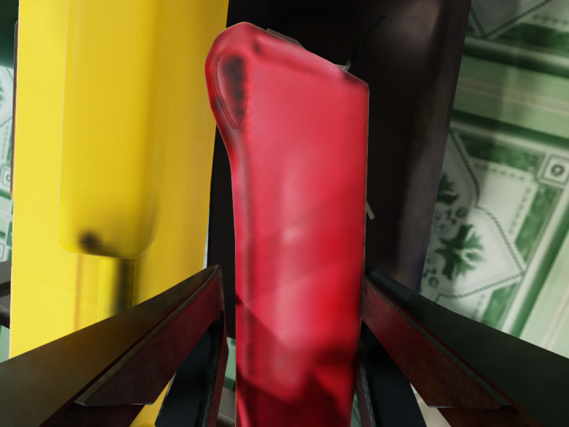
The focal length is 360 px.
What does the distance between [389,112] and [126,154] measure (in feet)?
0.966

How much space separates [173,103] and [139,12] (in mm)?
40

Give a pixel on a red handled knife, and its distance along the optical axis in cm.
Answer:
(299, 137), 8.2 cm

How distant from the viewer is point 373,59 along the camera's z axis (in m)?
0.345

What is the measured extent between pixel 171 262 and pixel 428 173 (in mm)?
189

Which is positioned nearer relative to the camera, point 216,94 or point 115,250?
point 216,94

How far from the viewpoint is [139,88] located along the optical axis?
10.3cm

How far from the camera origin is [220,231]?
0.301 meters

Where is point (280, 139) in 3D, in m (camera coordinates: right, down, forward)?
(-0.001, -0.017, 0.082)

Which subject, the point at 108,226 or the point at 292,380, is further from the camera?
the point at 108,226

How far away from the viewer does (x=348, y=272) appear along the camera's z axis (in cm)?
8.0

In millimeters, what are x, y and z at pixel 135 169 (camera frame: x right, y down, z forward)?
(-44, -13, 106)

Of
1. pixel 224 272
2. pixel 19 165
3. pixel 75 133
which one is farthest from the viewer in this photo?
pixel 224 272

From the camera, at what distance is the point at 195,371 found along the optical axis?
3.06 inches

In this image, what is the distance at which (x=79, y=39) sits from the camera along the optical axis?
9.9 cm

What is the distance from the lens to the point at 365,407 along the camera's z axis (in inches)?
2.91

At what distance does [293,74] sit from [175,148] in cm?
8.0

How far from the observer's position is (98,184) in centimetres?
10.5
